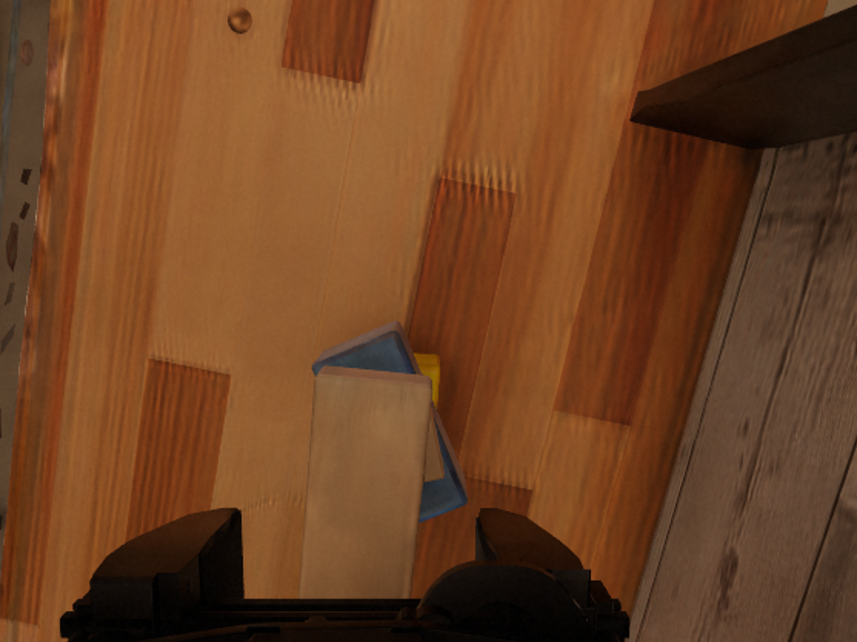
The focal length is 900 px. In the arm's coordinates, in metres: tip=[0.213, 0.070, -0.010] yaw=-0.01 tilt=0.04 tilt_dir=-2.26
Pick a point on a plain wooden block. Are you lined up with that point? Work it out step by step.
Plain wooden block: at (356, 556)
Spot straight below the gripper: (365, 517)
Gap right in the image: about -0.003 m
Gap up in the image: about -0.010 m
Image right, in the arm's axes = (cos(yaw), sin(yaw)) = (cos(-0.01), sin(-0.01)) = (1.000, -0.010)
Image up, in the arm's axes = (-sin(yaw), cos(yaw)) = (0.010, 1.000)
Move = gap right * image right + gap up * image up = -0.003 * (1.000, -0.010) + (-0.010) * (0.010, 1.000) = (-0.003, -0.010) m
New position = tip + move = (0.213, 0.070) + (-0.003, -0.010) = (0.210, 0.060) m
Length of the move = sqrt((-0.003)^2 + (-0.010)^2) = 0.010 m
Lined up (within 0.02 m)? 0.010 < 0.02, so yes
